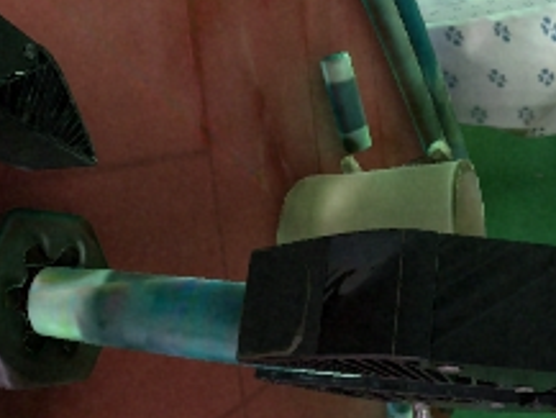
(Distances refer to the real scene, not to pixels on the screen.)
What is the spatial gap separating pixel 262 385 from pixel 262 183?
0.363 feet

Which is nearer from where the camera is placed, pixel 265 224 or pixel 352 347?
pixel 352 347

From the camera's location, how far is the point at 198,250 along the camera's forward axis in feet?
0.906

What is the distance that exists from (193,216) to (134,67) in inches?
2.87

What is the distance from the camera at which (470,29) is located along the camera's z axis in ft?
2.211

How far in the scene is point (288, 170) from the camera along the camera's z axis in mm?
359

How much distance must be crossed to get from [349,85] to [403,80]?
161 mm

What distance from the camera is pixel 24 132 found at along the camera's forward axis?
0.143m

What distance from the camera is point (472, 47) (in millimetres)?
684

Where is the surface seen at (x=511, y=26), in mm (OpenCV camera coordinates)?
(270, -222, 656)

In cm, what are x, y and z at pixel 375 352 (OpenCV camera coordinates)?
(1.8, 2.6, 10.6)

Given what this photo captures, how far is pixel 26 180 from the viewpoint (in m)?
0.194

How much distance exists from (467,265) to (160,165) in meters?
0.173

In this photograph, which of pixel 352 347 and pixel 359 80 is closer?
pixel 352 347

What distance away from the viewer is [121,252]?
0.232 m

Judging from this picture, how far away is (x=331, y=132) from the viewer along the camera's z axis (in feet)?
1.377
